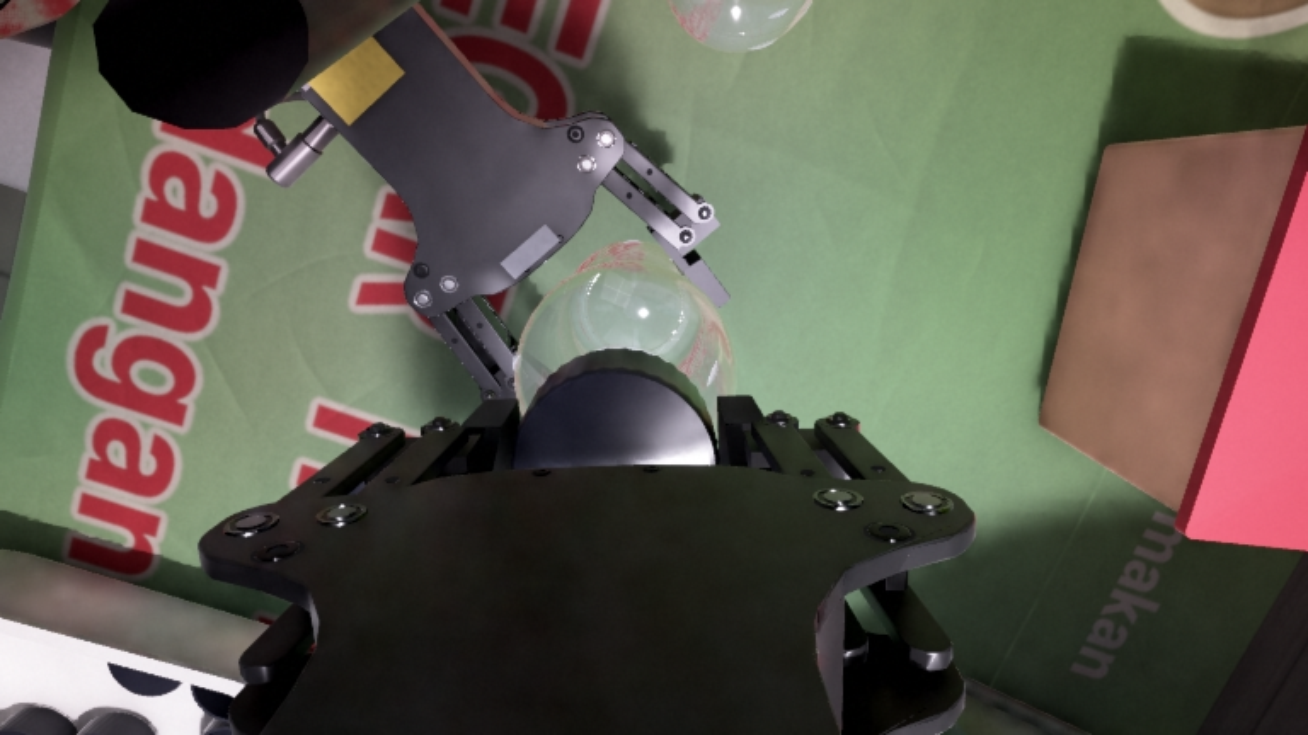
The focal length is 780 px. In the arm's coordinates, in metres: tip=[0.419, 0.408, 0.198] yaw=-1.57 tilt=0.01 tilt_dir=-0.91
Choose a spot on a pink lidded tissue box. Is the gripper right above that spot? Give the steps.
Pink lidded tissue box: pixel (1199, 252)
Going straight down, the gripper lands at: (635, 298)
Offset right in the image: about 0.209 m
Offset up in the image: about 0.026 m
Image right, in the arm's axes = (cos(yaw), sin(yaw)) = (cos(-1.57), sin(-1.57)) = (0.001, -1.000)
Image up, in the arm's axes = (-sin(yaw), cos(yaw)) = (1.000, 0.001)
Move = offset right * image right + offset up * image up = 0.209 * (0.001, -1.000) + 0.026 * (1.000, 0.001) = (0.026, -0.209) m
Goal = tip + move = (0.419, 0.408) + (0.026, -0.209) = (0.445, 0.199) m
Distance to move = sqrt(0.026^2 + (-0.209)^2) = 0.211 m
Lined up (within 0.02 m)? 0.211 >= 0.02, so no
